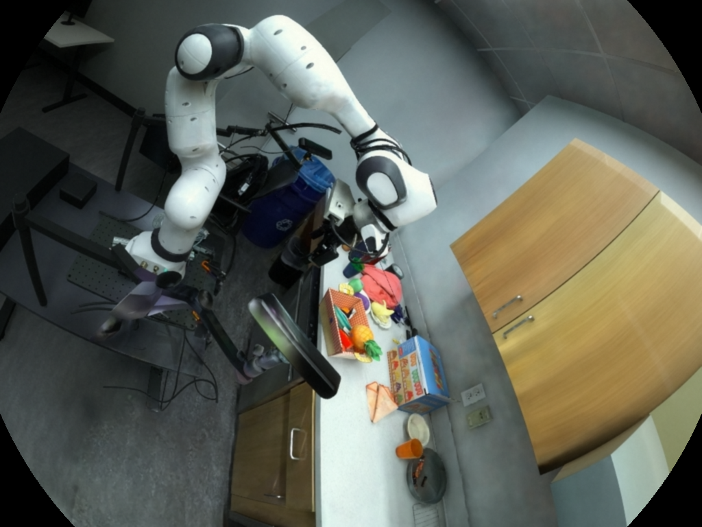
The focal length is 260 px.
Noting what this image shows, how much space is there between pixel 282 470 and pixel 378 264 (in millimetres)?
1290

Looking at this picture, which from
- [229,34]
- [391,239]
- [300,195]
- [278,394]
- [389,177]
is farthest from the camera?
[391,239]

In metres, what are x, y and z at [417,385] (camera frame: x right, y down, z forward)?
(0.258, 0.472, 0.919)

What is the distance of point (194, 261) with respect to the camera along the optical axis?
0.835 metres

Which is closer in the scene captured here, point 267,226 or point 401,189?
point 401,189

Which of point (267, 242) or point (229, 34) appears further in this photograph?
point (267, 242)

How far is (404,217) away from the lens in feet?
1.685

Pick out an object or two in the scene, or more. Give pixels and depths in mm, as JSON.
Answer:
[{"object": "stuffed pineapple", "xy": [359, 339], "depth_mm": 908}, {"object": "blue play food box", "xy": [416, 390], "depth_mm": 912}, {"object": "wooden drawer", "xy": [297, 493], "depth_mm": 569}, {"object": "cabinet door", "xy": [519, 250], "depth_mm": 776}]

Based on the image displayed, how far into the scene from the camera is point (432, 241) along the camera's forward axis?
1.722 metres

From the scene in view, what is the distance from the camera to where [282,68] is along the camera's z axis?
32.3cm

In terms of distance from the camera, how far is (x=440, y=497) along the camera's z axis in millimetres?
710

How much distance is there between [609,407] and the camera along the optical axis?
331mm

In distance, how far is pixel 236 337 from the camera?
1602mm

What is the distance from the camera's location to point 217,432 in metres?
1.106

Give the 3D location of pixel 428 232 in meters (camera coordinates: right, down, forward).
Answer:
(0.548, -0.222, 1.806)

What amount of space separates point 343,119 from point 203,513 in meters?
1.703

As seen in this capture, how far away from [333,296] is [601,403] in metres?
0.962

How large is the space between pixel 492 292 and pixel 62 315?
4.298 ft
